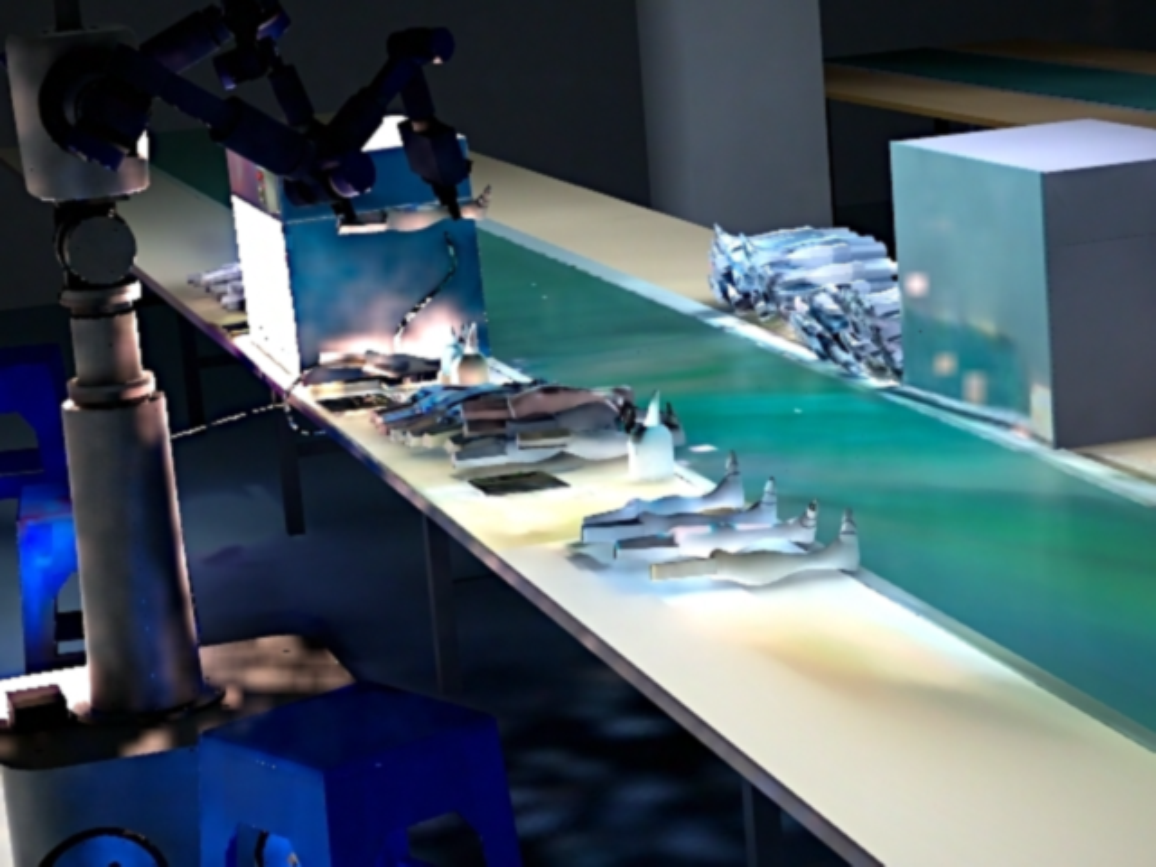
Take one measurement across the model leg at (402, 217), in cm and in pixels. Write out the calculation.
True size ≈ 19.3 cm
Edge pixels: (337, 220), (451, 216)
Apparent size = √((451 - 337)² + (220 - 216)²) = 114 px
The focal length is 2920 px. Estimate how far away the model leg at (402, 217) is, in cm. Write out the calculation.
Distance = focal length × true size / apparent size = 2920 × 19.3 / 114 = 494.4 cm
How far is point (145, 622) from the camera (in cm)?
459.2
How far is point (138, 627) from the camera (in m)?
4.591
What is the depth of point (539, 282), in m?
5.903
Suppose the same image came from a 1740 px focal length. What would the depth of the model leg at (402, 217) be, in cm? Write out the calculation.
Distance = focal length × true size / apparent size = 1740 × 19.3 / 114 = 294.6 cm
